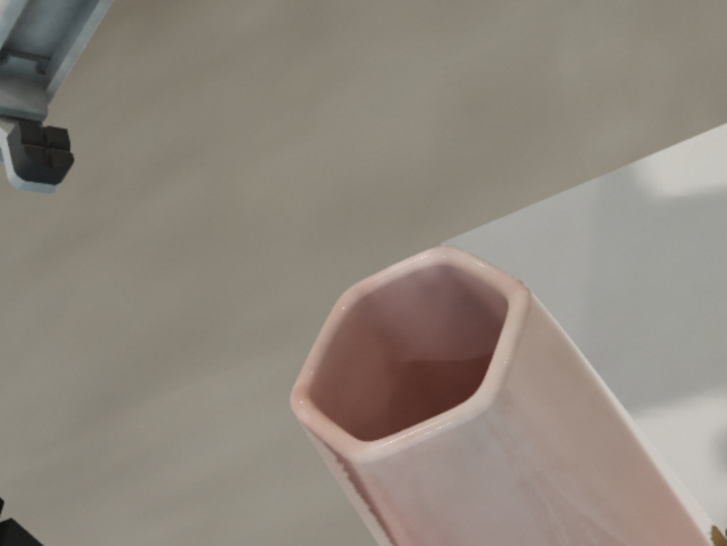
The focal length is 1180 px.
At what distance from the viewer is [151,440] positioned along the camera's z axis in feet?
6.509

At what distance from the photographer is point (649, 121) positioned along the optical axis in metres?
1.908

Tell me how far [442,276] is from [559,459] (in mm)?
60

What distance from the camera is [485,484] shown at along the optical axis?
0.269m

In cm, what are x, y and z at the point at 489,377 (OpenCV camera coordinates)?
(2.8, 2.3, 26.3)

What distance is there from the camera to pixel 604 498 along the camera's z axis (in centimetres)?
28.6

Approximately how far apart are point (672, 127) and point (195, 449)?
91.4cm

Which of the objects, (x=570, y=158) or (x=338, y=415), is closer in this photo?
(x=338, y=415)

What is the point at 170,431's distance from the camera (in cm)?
197.6

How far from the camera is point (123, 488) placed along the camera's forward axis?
1.930 metres

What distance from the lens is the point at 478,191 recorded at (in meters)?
2.010

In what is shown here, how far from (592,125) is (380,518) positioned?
5.791 feet

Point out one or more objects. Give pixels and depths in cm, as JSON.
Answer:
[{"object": "pink vase", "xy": [501, 520], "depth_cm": 27.5}]

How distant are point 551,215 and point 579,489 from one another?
1.162 ft

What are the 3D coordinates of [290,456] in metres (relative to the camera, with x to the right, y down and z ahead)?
(-0.110, 0.276, 1.777)

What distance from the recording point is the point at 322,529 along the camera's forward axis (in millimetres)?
1636

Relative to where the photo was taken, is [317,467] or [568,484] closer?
[568,484]

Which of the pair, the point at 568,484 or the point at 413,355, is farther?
the point at 413,355
